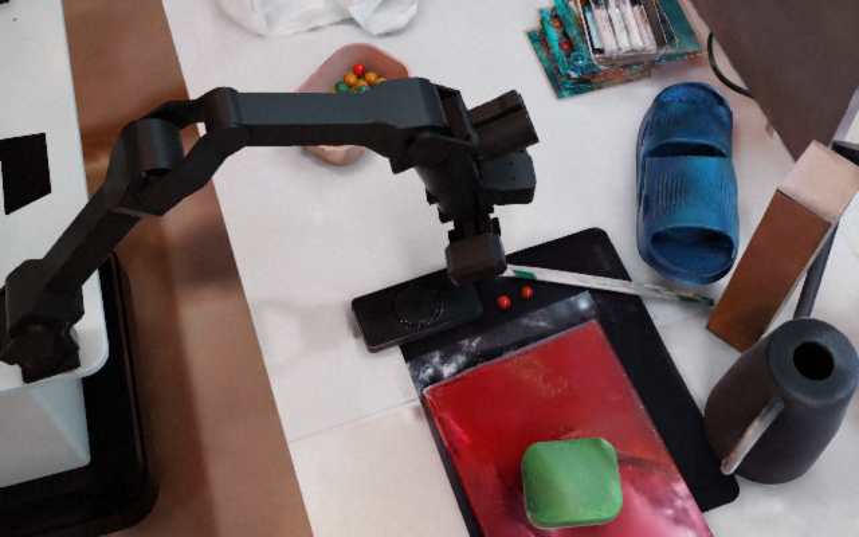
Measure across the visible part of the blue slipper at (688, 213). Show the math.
Real size ≈ 10.9 cm
Opposite edges: (640, 213), (737, 213)
Apparent size = 737 - 640 = 97 px
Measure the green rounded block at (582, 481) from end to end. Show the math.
Real size ≈ 9.8 cm
Opposite edges: (523, 487), (620, 478)
Apparent size = sqrt((620 - 523)^2 + (487 - 478)^2) = 97 px
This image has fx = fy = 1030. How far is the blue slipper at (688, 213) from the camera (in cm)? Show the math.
Distance from the camera = focal length * real size / apparent size = 1030 * 10.9 / 97 = 115.7 cm
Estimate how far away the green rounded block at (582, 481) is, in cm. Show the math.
Distance from the camera = focal length * real size / apparent size = 1030 * 9.8 / 97 = 104.1 cm
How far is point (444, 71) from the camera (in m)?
1.400
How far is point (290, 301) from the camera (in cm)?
122.4
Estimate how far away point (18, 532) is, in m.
1.712
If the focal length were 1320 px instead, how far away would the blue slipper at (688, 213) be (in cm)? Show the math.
Distance from the camera = focal length * real size / apparent size = 1320 * 10.9 / 97 = 148.3 cm
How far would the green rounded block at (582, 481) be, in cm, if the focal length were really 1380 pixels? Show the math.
Distance from the camera = focal length * real size / apparent size = 1380 * 9.8 / 97 = 139.4 cm
